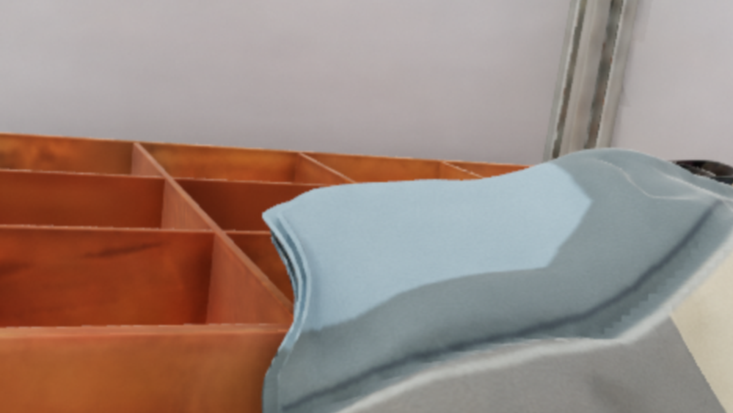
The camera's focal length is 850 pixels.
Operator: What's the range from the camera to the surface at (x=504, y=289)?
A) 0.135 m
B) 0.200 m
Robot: B
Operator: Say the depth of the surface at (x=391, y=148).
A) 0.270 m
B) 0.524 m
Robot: B
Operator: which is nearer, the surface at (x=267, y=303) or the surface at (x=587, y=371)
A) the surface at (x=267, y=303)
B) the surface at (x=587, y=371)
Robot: B
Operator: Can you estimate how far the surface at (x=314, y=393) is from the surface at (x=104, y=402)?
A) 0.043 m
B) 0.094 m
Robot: A
